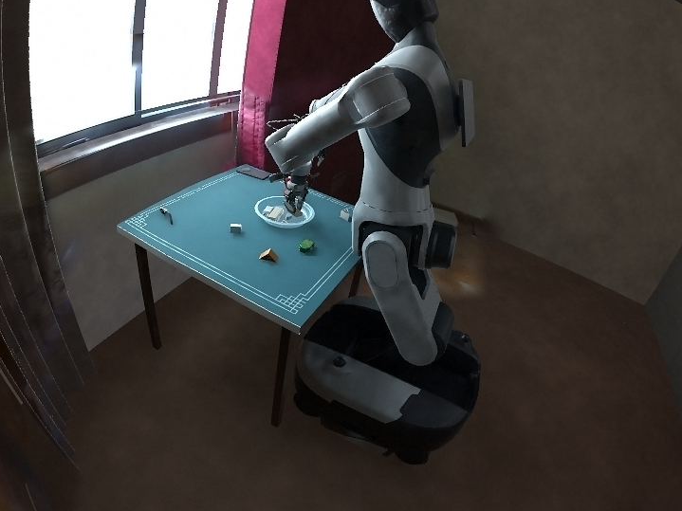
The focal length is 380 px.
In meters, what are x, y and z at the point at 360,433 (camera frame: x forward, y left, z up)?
(1.272, -0.075, -0.650)

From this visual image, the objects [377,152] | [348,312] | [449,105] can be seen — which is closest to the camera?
[449,105]

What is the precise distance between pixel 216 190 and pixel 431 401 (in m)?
1.202

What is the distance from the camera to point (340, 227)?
4.851 ft

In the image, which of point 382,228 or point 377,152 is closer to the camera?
point 377,152

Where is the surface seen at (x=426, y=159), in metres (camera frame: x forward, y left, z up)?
(0.982, -0.231, 0.259)

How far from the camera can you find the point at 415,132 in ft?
3.022

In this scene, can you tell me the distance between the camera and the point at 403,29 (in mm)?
876

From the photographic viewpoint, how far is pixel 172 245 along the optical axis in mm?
1174

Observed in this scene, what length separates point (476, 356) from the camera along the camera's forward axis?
57.80 inches

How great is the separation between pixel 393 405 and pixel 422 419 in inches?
4.48

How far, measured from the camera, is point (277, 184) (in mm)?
1700

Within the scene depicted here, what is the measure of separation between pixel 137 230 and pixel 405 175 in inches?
36.58

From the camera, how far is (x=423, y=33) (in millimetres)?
866

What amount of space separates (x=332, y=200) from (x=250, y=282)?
2.280ft

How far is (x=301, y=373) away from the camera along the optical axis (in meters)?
1.341

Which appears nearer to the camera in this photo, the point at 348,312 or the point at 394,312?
the point at 394,312

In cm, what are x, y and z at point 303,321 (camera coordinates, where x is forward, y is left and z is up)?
(101.0, 10.3, -18.0)

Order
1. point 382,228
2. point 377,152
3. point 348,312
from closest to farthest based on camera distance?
1. point 377,152
2. point 382,228
3. point 348,312

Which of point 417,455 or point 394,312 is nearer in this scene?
point 394,312

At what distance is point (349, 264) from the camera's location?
127.6 centimetres

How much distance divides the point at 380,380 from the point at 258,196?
89.2 centimetres

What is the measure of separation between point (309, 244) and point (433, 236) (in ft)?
1.414
